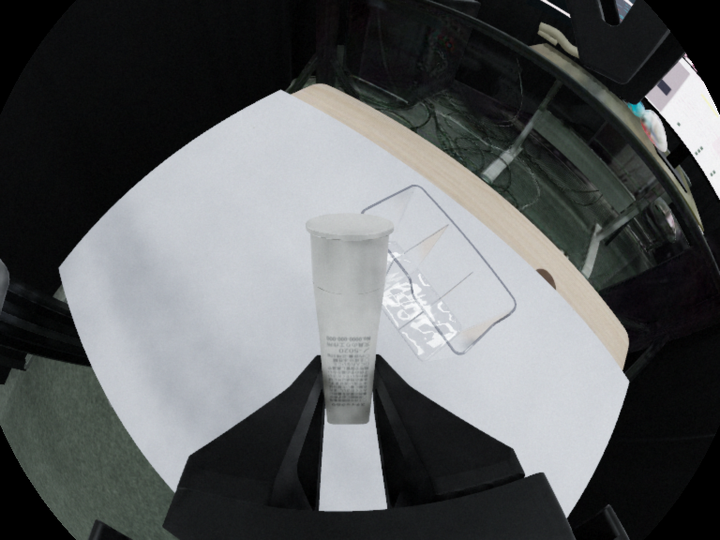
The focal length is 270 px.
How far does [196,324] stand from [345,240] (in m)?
0.252

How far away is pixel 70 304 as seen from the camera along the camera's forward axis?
0.720ft

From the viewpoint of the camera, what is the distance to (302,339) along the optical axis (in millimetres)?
253

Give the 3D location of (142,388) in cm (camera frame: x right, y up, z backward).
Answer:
(-23.9, -13.0, -20.8)

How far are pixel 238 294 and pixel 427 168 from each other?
1.036ft

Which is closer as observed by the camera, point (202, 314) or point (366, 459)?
point (366, 459)

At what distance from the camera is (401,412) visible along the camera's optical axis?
60 millimetres

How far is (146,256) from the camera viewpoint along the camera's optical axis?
26.4cm

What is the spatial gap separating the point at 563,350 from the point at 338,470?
0.305 meters

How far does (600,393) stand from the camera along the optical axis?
0.250 meters

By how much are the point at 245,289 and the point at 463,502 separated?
0.897 feet

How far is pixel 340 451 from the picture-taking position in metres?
0.215

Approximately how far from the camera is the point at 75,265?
23.9 centimetres

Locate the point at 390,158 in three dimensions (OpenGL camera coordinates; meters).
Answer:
(0.043, 0.155, -0.354)

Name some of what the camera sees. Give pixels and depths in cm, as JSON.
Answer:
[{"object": "white glue stick", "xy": [345, 395], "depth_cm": 9.8}]

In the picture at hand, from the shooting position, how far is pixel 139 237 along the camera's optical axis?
0.889ft

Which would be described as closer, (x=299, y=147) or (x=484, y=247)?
(x=484, y=247)

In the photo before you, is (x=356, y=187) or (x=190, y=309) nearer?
(x=190, y=309)
